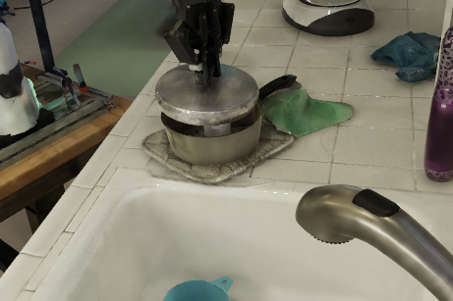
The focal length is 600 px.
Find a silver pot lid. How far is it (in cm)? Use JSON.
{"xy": [175, 95], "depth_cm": 88.0}
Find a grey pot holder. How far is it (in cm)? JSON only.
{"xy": [280, 139], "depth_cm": 93.5}
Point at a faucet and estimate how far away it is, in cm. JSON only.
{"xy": [397, 227], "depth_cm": 44.9}
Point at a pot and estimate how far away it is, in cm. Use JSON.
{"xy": [203, 145], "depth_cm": 87.6}
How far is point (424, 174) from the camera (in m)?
0.83
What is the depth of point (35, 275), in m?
0.75
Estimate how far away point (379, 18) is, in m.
1.34
